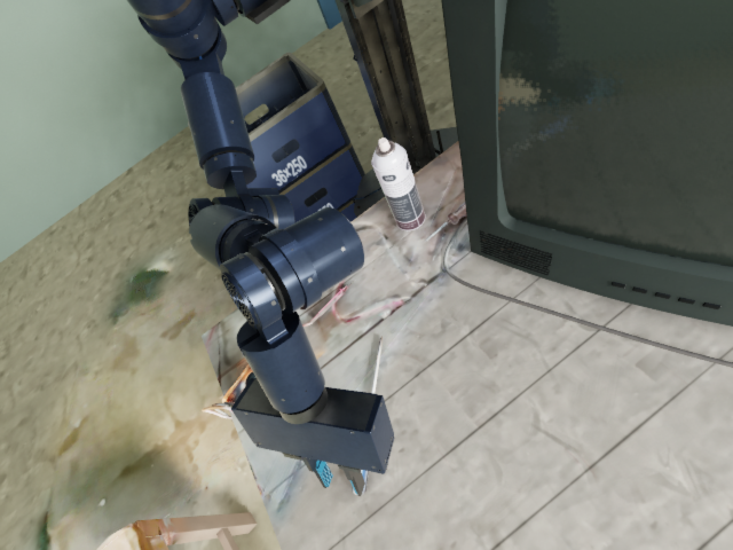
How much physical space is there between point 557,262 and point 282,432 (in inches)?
16.09

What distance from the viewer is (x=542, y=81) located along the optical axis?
32.5 cm

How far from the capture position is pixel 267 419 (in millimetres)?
391

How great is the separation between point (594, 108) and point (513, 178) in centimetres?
12.3

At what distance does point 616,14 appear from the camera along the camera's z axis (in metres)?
0.26

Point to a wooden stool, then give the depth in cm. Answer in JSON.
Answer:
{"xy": [128, 537], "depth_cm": 90.5}

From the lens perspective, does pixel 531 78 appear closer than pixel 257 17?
Yes

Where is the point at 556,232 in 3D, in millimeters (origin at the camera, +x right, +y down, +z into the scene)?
(240, -54, 478)

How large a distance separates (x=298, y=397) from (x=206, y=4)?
1.832 ft

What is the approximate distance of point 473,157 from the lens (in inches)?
17.42

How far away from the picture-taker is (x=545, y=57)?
309 mm

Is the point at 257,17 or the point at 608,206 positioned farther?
the point at 257,17

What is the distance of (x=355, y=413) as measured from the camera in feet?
1.20

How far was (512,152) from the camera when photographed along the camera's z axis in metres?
0.41

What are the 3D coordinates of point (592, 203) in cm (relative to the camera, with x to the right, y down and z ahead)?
(24.2, -7.7, 40.3)

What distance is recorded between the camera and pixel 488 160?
0.43 m

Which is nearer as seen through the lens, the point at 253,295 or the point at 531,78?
the point at 253,295

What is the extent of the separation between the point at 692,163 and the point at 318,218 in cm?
31.5
